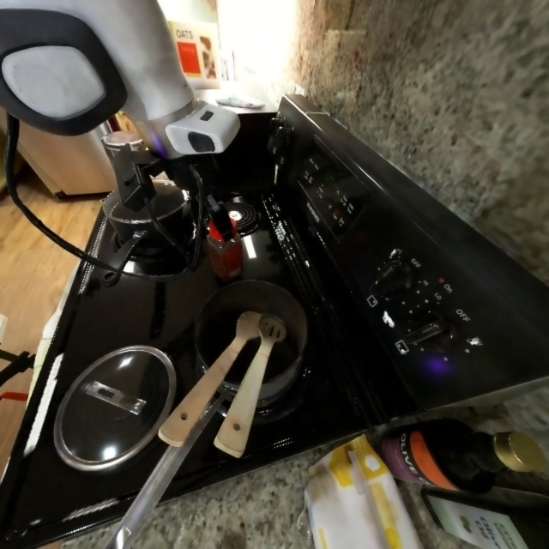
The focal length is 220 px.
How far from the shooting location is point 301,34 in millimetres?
609

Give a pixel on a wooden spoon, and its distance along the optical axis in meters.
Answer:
(196, 401), 0.236 meters

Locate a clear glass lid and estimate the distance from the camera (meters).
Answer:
(134,392), 0.358 meters

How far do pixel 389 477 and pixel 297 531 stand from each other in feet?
0.52

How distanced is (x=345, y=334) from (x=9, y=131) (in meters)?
0.55

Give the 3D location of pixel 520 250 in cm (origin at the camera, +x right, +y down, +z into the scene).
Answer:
(26.6, -2.6, 24.0)

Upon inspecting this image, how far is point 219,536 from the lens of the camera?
0.33 m

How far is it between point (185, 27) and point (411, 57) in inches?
30.01

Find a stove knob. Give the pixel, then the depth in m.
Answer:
[393, 288], 0.290 m

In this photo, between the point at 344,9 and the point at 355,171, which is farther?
the point at 344,9

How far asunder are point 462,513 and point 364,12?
0.78m

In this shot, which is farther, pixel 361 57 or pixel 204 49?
pixel 204 49

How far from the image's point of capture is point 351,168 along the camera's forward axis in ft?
1.23

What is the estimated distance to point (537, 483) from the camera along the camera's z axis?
0.857ft

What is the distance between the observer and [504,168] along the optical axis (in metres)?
0.24

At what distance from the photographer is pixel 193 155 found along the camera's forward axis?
301 mm

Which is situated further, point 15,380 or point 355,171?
point 15,380

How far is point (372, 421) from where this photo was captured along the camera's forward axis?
14.58 inches

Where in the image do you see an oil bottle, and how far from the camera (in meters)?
(448,442), 0.267 meters

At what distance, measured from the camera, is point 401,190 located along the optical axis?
0.31 m

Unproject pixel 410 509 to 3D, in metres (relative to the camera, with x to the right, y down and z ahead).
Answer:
(0.217, 0.375, 0.354)
